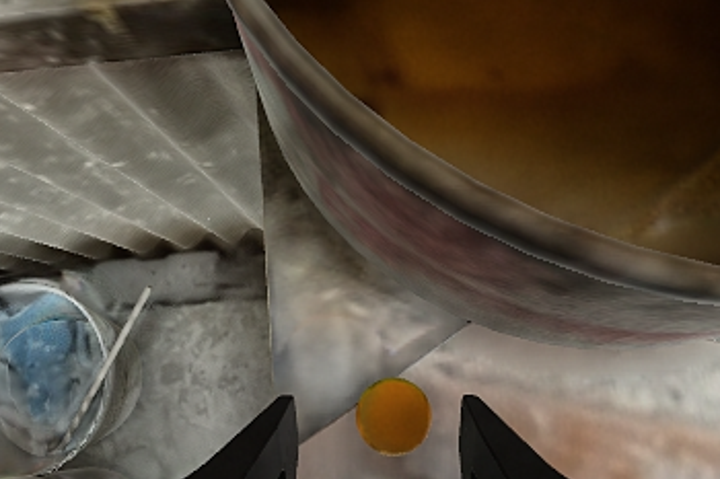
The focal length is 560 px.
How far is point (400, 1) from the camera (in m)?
0.145
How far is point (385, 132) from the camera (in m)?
0.069
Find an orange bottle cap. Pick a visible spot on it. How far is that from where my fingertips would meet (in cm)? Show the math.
Where the fingertips would meet: pixel (378, 419), depth ≈ 11.6 cm
Orange bottle cap: pixel (387, 428), depth ≈ 13.0 cm
Forward = object depth - fingertip depth = 13.0 - 11.6 = 1.4 cm
Right of the fingertips ≈ 0.2 cm
Down from the fingertips ≈ 0.6 cm
Straight-line distance = sqrt(forward^2 + right^2 + down^2) = sqrt(1.4^2 + 0.2^2 + 0.6^2) = 1.5 cm
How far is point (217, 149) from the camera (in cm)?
54.5
